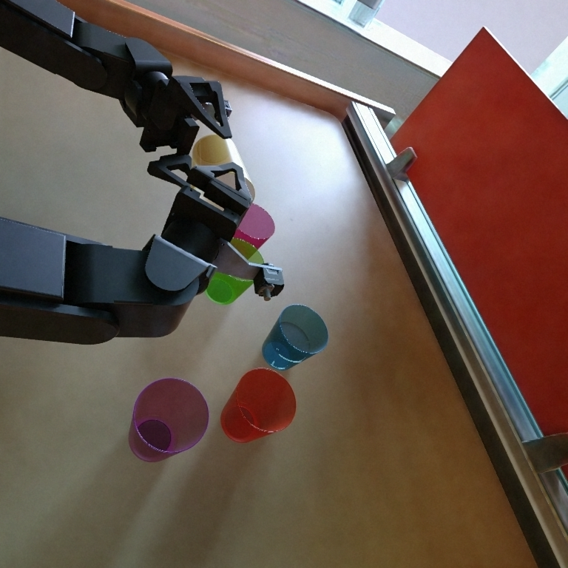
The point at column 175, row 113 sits 20.5 inches from the camera.
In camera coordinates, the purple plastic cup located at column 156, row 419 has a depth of 19.7 inches.
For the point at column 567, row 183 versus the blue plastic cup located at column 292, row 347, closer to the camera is the blue plastic cup located at column 292, row 347.
